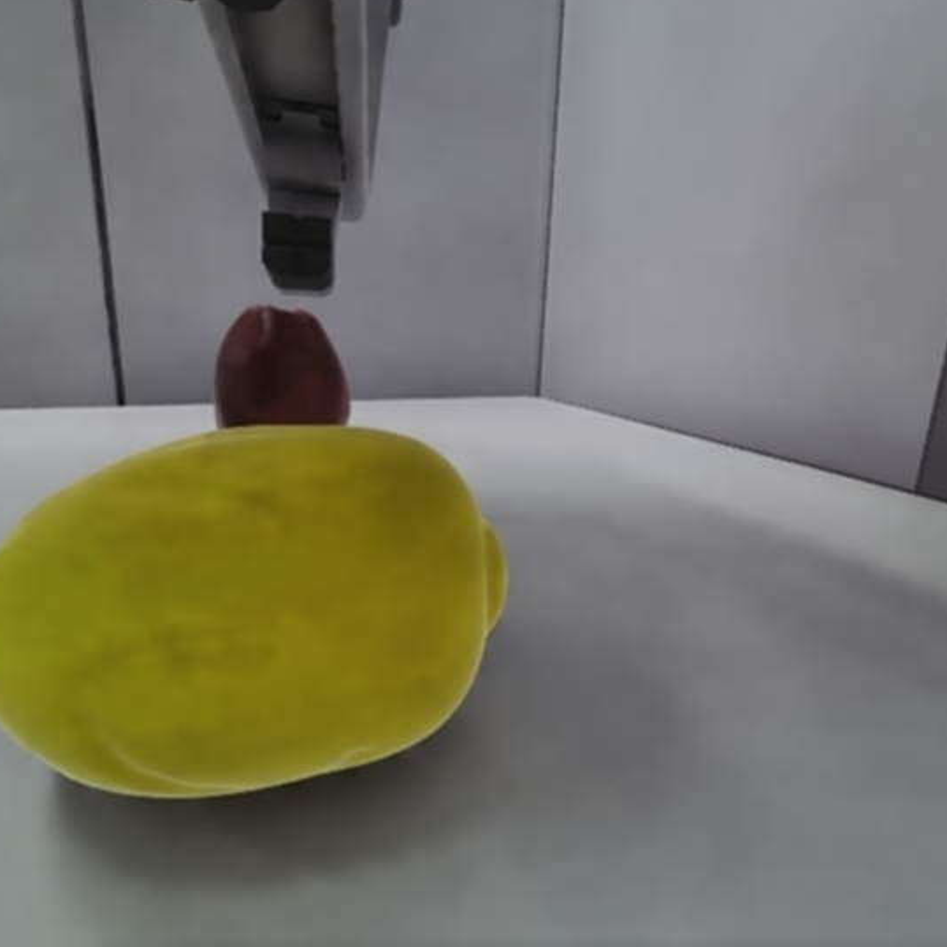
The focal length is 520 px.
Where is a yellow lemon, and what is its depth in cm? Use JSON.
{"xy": [79, 638], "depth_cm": 6.1}
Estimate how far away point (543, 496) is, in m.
0.247
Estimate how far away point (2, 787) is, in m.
0.086
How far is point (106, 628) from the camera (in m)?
0.061
